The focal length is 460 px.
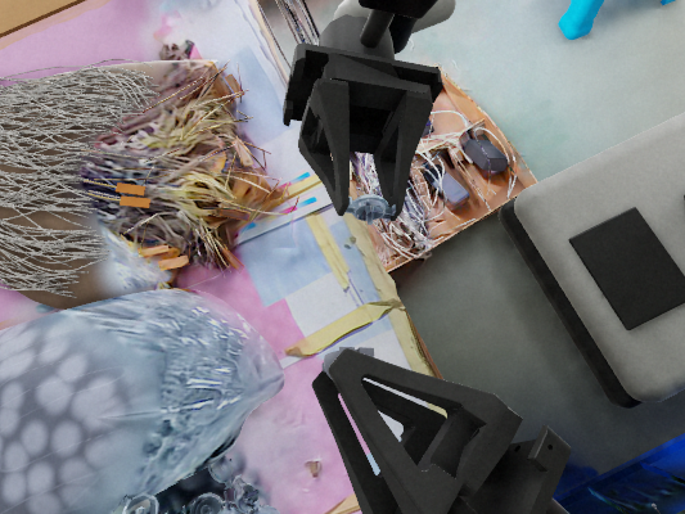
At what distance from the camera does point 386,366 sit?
222 mm

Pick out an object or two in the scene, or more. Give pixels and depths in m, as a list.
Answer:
- bright blue stool [572, 23]: 1.210 m

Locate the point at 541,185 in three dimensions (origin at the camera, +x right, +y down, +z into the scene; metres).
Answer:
(0.410, -0.147, 0.942)

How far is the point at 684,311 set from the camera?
847 millimetres

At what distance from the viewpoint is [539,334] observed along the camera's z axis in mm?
1052

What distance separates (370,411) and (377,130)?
0.209 metres

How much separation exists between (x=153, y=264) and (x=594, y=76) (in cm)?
125.1

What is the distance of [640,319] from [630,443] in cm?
32.2

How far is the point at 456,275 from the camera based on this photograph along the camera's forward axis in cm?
110.3

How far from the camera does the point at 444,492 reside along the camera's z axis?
187 mm

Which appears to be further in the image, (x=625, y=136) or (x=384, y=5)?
(x=625, y=136)

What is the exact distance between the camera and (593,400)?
1.007 meters

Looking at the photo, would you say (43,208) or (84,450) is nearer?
(84,450)

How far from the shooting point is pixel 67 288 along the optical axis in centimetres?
40.8

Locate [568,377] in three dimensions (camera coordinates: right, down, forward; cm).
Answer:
(50.6, 26.9, 102.3)

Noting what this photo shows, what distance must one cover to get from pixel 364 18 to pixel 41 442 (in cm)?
36.7

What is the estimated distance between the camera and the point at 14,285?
0.415 metres

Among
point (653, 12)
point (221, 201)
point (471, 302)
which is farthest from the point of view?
point (653, 12)
